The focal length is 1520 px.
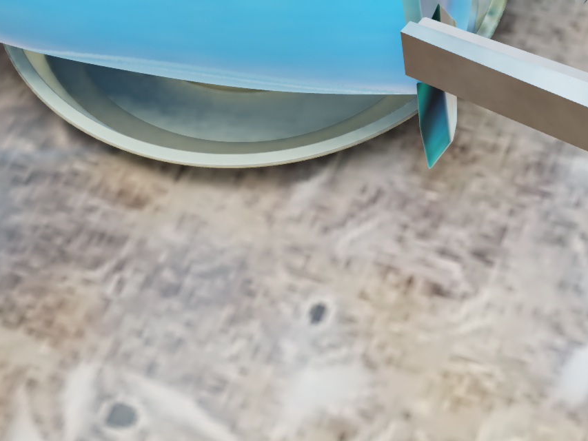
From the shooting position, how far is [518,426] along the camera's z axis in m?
0.377

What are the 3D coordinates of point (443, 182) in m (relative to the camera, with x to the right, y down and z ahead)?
(0.041, -0.010, 0.419)

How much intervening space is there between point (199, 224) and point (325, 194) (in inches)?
1.40

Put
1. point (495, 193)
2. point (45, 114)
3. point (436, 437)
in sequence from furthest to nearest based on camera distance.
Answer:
point (45, 114) → point (495, 193) → point (436, 437)

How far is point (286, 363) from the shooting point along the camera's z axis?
39.2 centimetres

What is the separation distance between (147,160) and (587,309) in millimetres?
130

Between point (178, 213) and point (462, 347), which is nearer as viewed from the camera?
point (462, 347)

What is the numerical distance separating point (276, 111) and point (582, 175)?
0.088m

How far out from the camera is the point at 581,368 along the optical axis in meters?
0.385

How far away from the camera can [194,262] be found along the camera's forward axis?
411mm

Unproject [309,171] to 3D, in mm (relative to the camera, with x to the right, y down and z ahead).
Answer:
(4, -14, 425)

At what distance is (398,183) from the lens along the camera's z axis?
0.420 m

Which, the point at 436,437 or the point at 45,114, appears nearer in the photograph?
the point at 436,437

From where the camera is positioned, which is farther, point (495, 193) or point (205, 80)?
point (495, 193)

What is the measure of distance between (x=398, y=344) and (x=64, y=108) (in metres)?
0.114

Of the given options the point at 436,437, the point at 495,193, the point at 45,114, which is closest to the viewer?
the point at 436,437

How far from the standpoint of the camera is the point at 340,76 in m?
0.364

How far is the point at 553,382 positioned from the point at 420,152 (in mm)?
79

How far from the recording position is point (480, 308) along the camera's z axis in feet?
1.301

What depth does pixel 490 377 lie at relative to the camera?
0.385m

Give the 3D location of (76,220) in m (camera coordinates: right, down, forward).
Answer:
(-0.060, 0.000, 0.422)

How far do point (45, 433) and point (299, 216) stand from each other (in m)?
0.091

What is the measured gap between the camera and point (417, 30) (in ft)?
0.996
